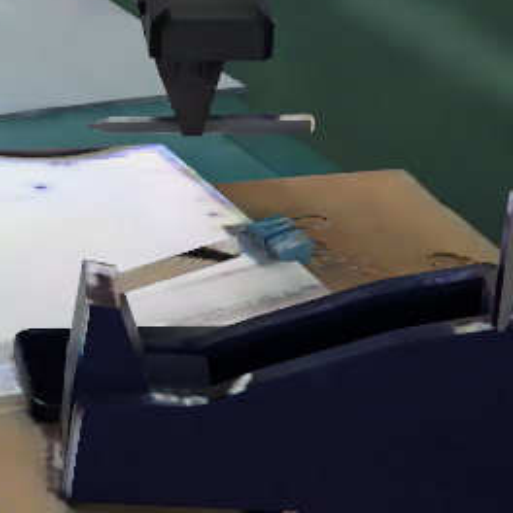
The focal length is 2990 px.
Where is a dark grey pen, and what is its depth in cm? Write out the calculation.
Location: (271, 127)
Edges: (205, 124), (314, 124)
Span in pixels = 314 - 205 = 109 px
True span ~ 5.8 cm
Depth = focal length * true span / span in pixels = 2990 * 5.8 / 109 = 159.1 cm
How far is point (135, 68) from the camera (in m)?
1.850
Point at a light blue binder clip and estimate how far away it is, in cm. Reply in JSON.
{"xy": [269, 232], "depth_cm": 159.2}
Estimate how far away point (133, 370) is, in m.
1.309
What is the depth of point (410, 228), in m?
1.640
